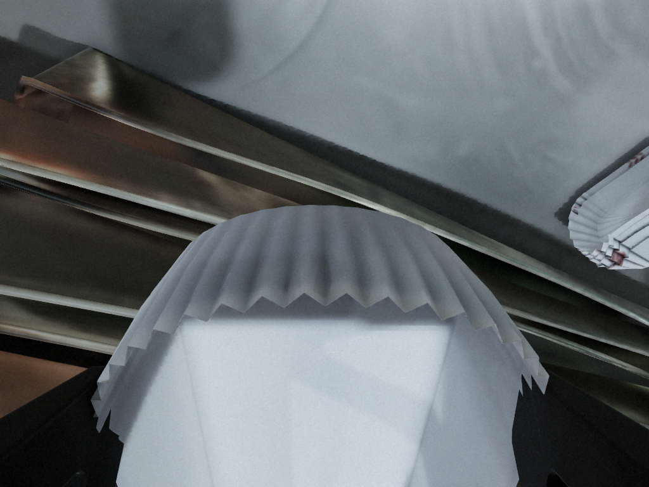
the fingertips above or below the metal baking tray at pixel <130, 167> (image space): Below
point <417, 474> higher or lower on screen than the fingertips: Lower
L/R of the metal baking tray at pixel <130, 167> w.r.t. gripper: Left
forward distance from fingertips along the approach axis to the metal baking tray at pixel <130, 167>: 25 centimetres
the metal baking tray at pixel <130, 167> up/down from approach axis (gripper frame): Down: 6 centimetres
